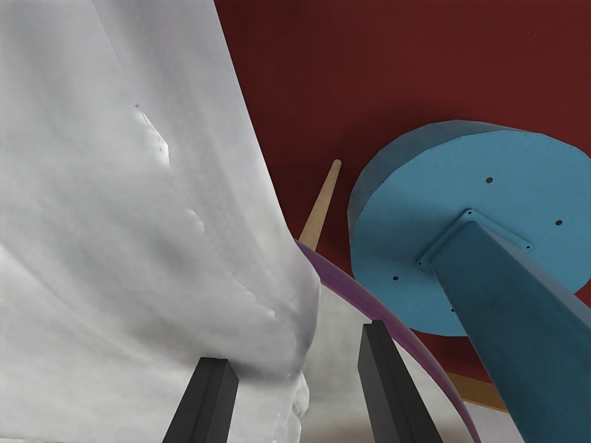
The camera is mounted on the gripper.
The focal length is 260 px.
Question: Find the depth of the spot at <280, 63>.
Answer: 76.0 centimetres.

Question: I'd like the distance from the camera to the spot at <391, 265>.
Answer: 67.2 centimetres.

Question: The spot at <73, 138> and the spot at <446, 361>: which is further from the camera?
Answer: The spot at <446, 361>.

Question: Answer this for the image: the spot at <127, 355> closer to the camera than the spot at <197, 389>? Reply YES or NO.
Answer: NO.

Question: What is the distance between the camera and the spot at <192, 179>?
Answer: 4.2 centimetres.

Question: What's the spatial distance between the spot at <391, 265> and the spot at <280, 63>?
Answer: 64.7 centimetres.

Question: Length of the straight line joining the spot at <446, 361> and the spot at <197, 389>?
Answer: 144.2 centimetres.

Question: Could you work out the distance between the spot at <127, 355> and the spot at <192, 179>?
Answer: 8.9 centimetres.

